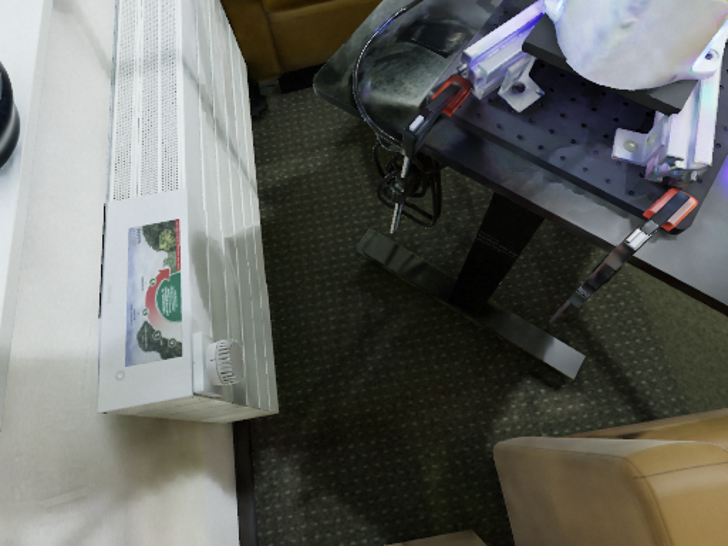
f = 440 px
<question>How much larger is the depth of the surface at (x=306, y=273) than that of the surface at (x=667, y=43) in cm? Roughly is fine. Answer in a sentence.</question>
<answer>Measured from the camera, the surface at (x=306, y=273) sits behind the surface at (x=667, y=43) by 84 cm.</answer>
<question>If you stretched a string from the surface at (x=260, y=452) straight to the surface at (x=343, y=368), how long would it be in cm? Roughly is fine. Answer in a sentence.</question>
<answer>The actual distance between the surface at (x=260, y=452) and the surface at (x=343, y=368) is close to 28 cm.</answer>
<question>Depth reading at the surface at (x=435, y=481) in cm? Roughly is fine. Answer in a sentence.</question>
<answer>The camera is separated from the surface at (x=435, y=481) by 103 cm.</answer>
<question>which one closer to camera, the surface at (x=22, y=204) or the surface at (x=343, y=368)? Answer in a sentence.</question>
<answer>Measured from the camera, the closer of the surface at (x=22, y=204) and the surface at (x=343, y=368) is the surface at (x=22, y=204).</answer>
